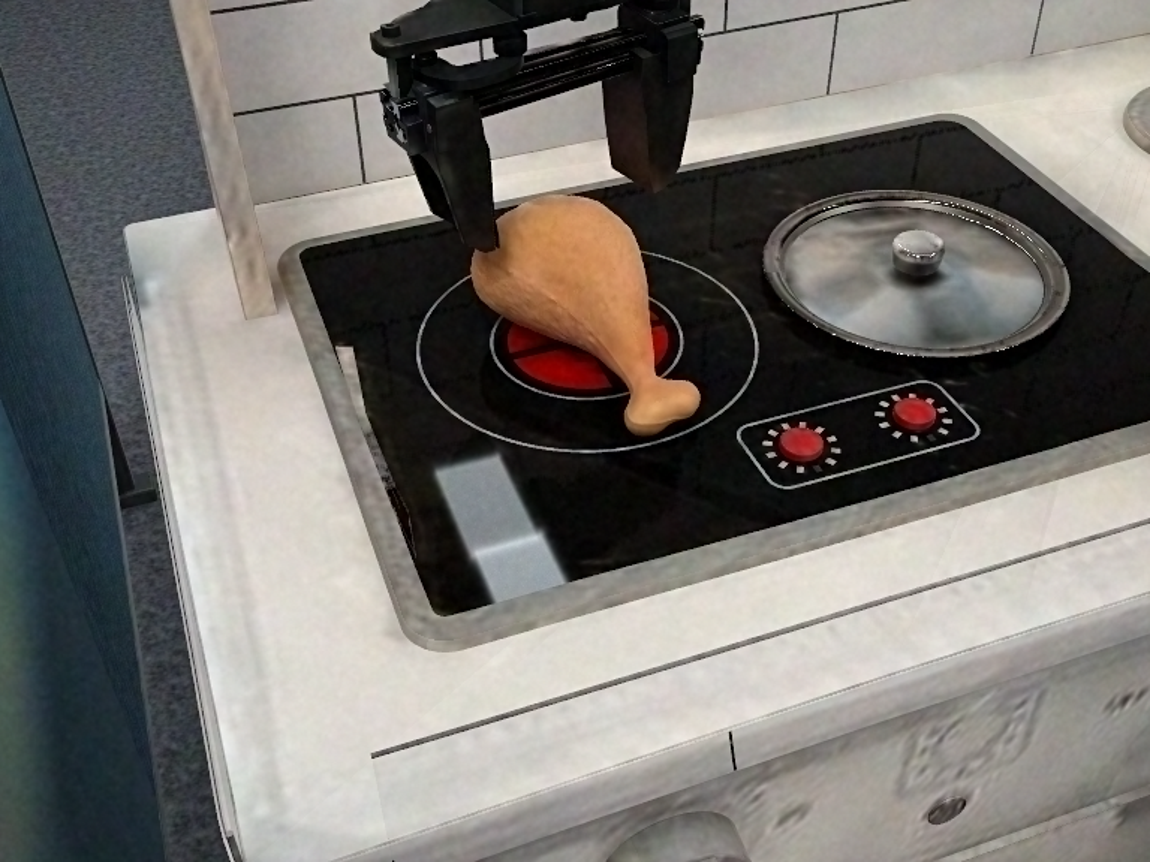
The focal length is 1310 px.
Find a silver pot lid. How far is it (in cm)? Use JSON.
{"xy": [851, 288], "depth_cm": 42.6}
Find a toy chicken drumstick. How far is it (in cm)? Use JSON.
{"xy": [574, 291], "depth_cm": 38.3}
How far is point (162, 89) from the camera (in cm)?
199.7
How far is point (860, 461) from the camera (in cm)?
36.8
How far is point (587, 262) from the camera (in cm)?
38.2
